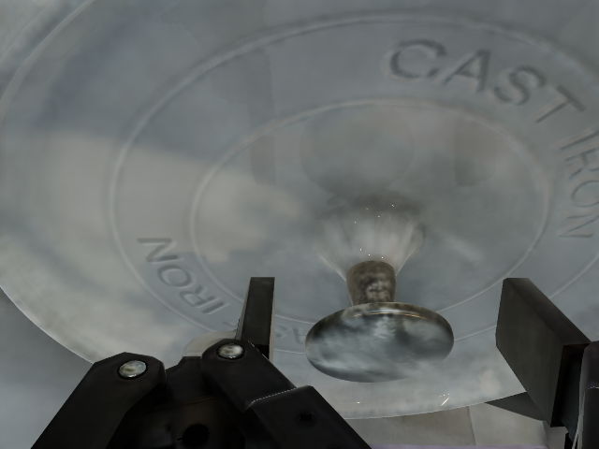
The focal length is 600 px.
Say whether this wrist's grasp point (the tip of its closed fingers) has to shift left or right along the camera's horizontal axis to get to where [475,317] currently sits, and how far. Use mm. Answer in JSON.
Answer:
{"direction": "right", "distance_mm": 40}

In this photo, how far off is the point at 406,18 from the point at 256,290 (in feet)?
0.243

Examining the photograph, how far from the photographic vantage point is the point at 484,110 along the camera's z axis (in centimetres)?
14.3

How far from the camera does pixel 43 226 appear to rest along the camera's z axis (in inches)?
6.66

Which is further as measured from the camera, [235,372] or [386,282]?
[386,282]

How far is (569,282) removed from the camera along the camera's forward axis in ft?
0.655

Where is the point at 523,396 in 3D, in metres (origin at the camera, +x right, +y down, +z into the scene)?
(0.121, 0.093, 0.322)

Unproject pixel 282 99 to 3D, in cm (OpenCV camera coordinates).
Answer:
(-0.4, -2.9, 13.9)

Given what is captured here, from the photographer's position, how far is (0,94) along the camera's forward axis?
0.390ft

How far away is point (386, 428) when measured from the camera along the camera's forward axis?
350mm

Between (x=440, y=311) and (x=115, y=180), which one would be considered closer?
(x=115, y=180)

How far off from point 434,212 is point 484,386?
0.340ft

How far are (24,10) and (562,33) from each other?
0.350ft

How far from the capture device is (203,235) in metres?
0.178

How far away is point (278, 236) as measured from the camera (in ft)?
0.588

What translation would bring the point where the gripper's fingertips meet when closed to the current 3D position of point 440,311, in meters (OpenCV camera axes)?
(0.026, 0.010, 0.043)

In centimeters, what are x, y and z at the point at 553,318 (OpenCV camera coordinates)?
(5.9, 2.2, 13.8)

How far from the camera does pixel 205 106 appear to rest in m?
0.140

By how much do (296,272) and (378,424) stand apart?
0.190 metres

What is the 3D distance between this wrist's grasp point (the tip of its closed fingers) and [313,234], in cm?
2.8

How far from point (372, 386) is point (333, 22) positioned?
17.1cm

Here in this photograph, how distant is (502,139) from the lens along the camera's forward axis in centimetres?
15.0

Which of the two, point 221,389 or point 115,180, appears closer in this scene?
point 221,389

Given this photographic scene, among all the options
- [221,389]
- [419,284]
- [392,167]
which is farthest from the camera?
[419,284]

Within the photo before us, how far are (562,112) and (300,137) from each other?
2.50 inches

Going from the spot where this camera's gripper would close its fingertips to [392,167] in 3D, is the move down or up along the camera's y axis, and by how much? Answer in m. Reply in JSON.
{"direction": "up", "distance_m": 0.036}

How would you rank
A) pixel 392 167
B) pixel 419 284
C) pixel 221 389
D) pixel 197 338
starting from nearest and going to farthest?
pixel 221 389
pixel 197 338
pixel 392 167
pixel 419 284
